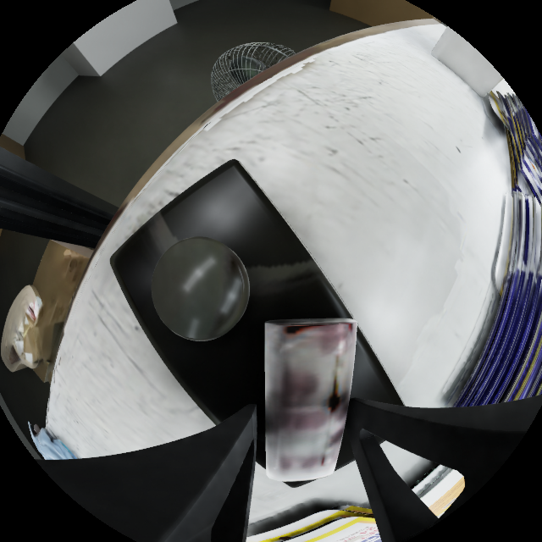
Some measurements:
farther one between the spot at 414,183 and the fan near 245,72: The fan near 245,72
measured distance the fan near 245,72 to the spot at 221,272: 669 millimetres
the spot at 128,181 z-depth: 879 millimetres
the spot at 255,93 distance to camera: 88 millimetres
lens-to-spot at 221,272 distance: 65 millimetres
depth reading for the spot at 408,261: 82 millimetres
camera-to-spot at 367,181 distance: 85 millimetres
